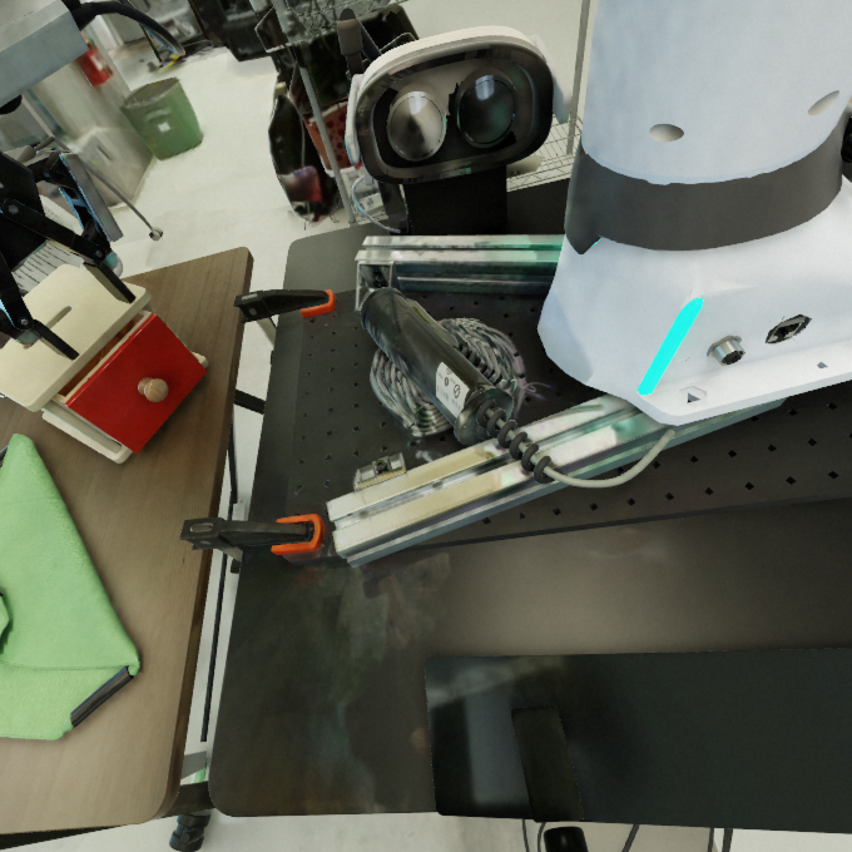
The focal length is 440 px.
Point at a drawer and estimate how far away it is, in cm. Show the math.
Pixel: (157, 382)
Edge pixels: (104, 357), (166, 419)
Size in pixels = sqrt((166 - 104)^2 + (419 - 357)^2) = 88 px
Actual size ≈ 8.7 cm
Depth = focal length * actual size / size in pixels = 440 * 8.7 / 88 = 43.5 cm
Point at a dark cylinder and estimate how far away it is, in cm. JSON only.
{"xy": [406, 343], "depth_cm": 36.9}
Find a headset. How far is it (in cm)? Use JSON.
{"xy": [410, 120], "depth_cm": 39.7}
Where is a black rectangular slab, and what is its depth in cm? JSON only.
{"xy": [771, 763], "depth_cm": 23.1}
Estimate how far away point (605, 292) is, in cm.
26.6
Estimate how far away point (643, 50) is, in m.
0.176
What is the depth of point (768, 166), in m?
0.192
